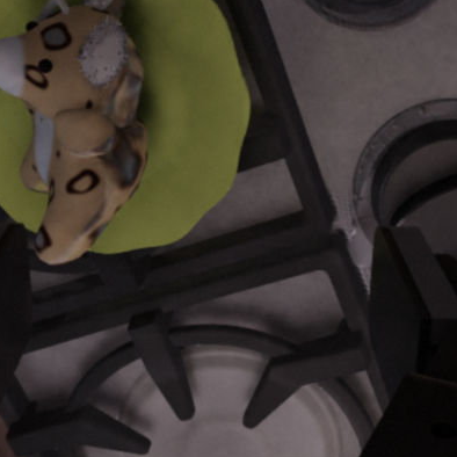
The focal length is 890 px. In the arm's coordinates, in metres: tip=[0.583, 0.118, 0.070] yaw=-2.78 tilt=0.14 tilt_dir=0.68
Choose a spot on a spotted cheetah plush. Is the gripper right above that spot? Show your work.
Spotted cheetah plush: at (81, 79)
Spot straight below the gripper: (263, 99)
Gap right in the image ~ -0.038 m
Gap up in the image ~ 0.018 m
Image right, in the arm's axes = (cos(yaw), sin(yaw)) = (cos(-2.78), sin(-2.78)) = (-0.935, -0.354)
Image up, in the arm's axes = (-sin(yaw), cos(yaw)) = (0.354, -0.935)
Move = gap right * image right + gap up * image up = -0.038 * (-0.935, -0.354) + 0.018 * (0.354, -0.935) = (0.042, -0.003) m
New position = tip + move = (0.583, 0.118) + (0.042, -0.003) = (0.625, 0.115) m
Distance to move = sqrt(0.042**2 + (-0.003)**2) = 0.042 m
Lined up (within 0.02 m)? 0.042 >= 0.02, so no
